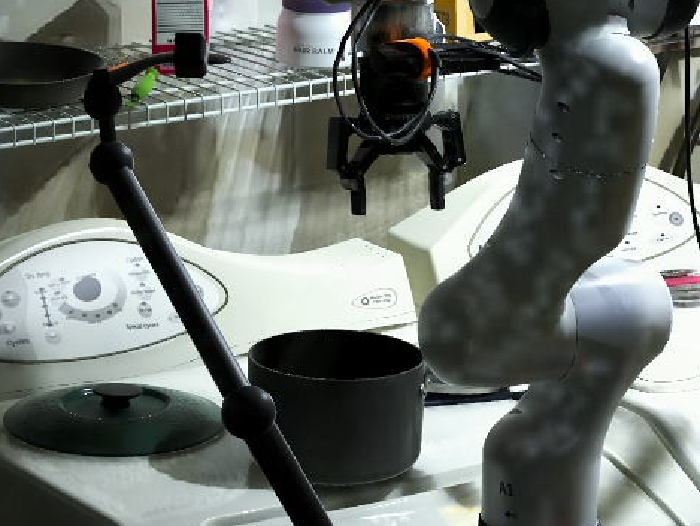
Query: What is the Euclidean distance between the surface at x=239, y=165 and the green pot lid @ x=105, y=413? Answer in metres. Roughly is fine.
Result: I'd say 0.7 meters.
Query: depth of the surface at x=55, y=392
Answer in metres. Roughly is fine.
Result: That's 3.7 meters.
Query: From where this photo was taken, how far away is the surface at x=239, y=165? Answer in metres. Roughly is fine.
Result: About 4.3 meters.
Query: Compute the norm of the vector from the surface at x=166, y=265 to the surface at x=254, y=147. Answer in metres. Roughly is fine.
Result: Just about 1.6 meters.
